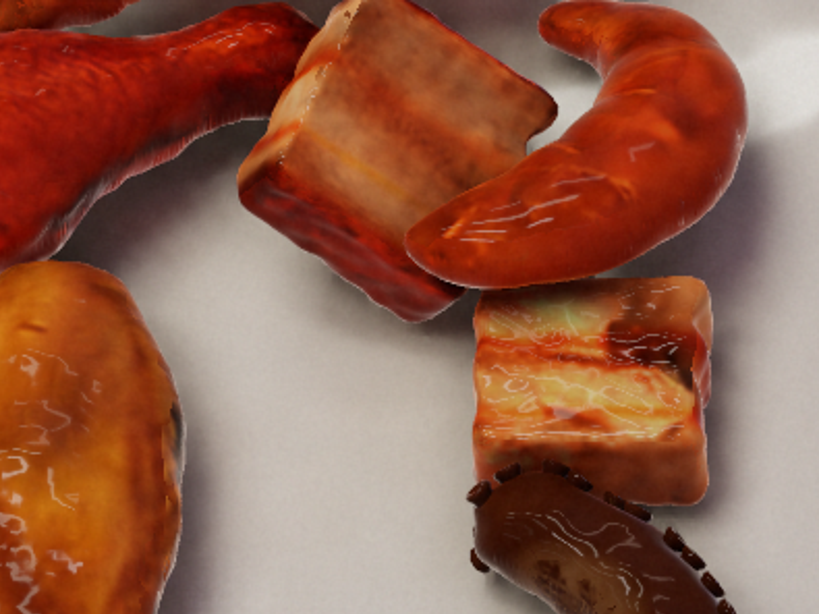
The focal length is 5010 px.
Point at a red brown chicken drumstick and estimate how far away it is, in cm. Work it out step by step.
Pixel: (21, 104)
Endpoints: (29, 29), (52, 254)
Apparent span = √((52 - 29)² + (254 - 29)²) = 226 px
Real span ≈ 3.1 cm
Distance from the camera = focal length × real span / apparent span = 5010 × 3.1 / 226 = 68.7 cm
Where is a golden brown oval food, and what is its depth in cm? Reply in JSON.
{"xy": [61, 540], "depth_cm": 64.0}
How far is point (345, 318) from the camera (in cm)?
68.5
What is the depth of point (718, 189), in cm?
66.4
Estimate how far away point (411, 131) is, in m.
0.67
